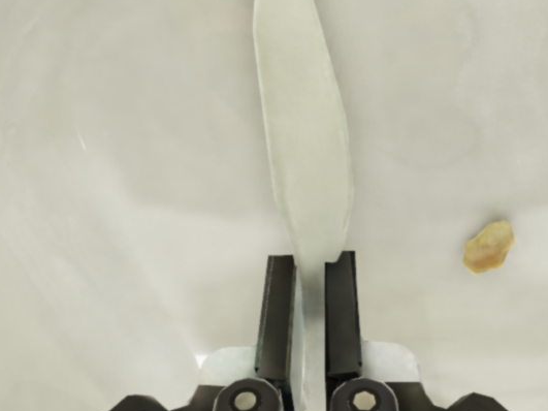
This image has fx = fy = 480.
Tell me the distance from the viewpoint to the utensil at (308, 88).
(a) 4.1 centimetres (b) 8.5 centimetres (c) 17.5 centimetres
(b) 8.5 centimetres
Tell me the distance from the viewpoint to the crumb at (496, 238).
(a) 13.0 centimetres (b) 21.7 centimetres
(a) 13.0 centimetres
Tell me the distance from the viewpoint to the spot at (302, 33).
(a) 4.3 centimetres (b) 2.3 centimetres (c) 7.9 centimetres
(c) 7.9 centimetres
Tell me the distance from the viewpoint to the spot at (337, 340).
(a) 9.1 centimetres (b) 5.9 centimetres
(a) 9.1 centimetres
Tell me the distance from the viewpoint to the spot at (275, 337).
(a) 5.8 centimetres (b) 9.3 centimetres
(b) 9.3 centimetres
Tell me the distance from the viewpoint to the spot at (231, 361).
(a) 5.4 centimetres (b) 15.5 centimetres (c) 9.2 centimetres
(c) 9.2 centimetres
